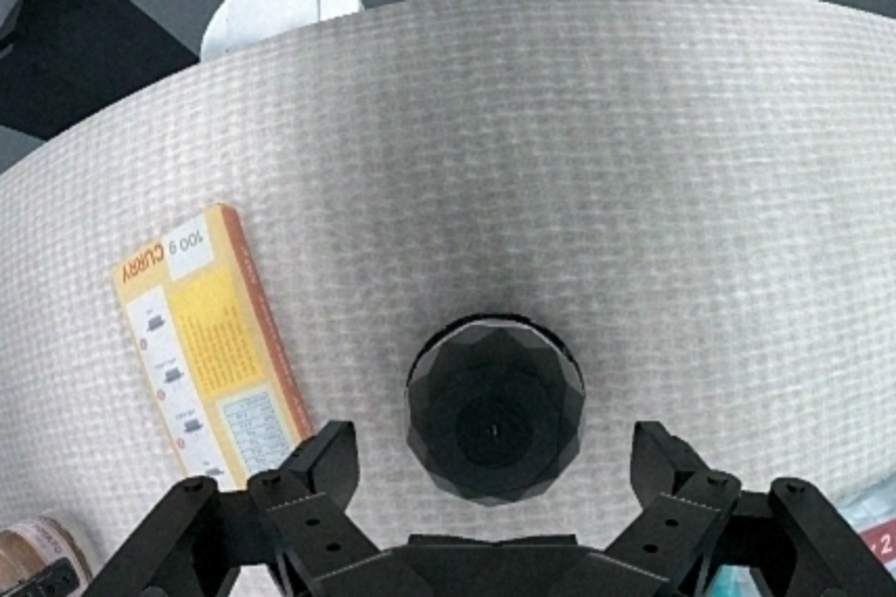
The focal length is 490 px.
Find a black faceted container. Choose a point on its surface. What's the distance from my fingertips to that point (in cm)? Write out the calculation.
Where the fingertips would meet: pixel (494, 443), depth: about 15.3 cm
Black faceted container: pixel (467, 432), depth: about 16.4 cm
Forward = object depth - fingertip depth = 16.4 - 15.3 = 1.1 cm
Right of the fingertips: about -0.9 cm
Down from the fingertips: about -0.2 cm
Total distance = sqrt(forward^2 + right^2 + down^2) = sqrt(1.1^2 + (-0.9)^2 + (-0.2)^2) = 1.4 cm
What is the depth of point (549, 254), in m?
0.232
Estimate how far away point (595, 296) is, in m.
0.235
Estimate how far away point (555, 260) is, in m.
0.232
